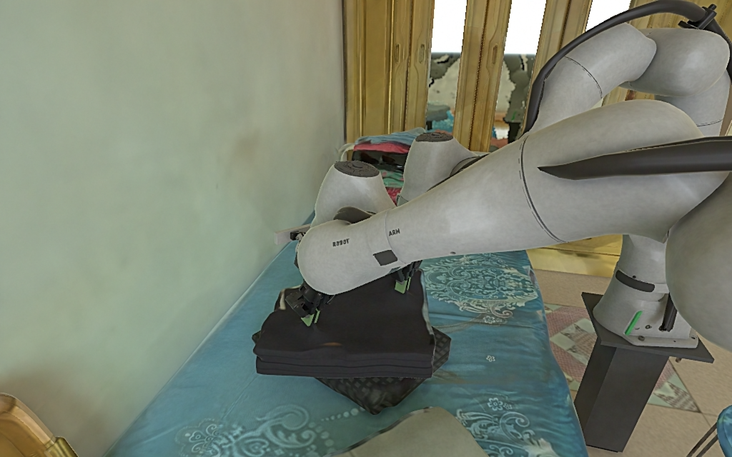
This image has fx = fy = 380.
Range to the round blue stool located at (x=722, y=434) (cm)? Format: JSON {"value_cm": 72.6}
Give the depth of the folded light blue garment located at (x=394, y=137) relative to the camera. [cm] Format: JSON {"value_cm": 157.3}
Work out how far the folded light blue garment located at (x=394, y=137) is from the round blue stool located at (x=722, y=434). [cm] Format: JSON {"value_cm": 127.0}
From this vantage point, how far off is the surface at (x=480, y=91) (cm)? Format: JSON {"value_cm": 170.8}
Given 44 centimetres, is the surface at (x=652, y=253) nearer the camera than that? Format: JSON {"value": false}
